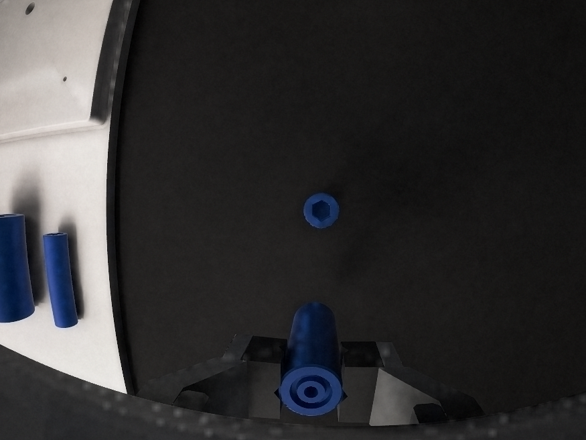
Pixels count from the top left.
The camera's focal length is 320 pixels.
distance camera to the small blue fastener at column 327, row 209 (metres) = 0.116
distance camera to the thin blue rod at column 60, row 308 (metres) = 0.133
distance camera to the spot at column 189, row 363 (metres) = 0.151
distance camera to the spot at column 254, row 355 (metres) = 0.074
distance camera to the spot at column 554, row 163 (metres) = 0.127
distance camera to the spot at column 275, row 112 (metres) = 0.137
